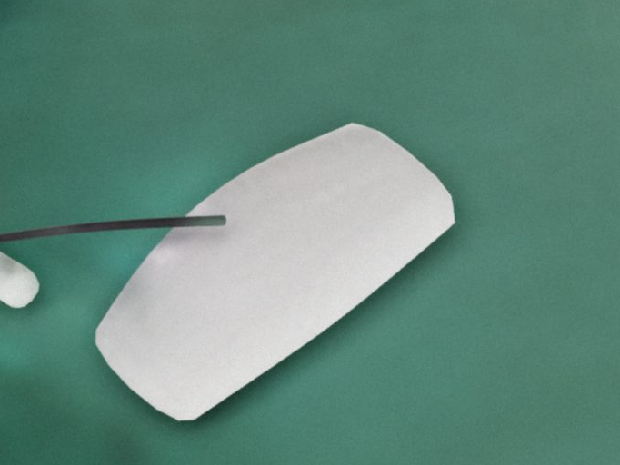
Query: Quick question, how long is the light grey curved slab, in m?
Result: Approximately 0.149 m.
Query: Please tell me the depth of the light grey curved slab as seen from the camera. In m, please.
Result: Approximately 0.211 m.
Query: Judging by the image, how wide do you think the light grey curved slab is, in m?
Result: Approximately 0.073 m.
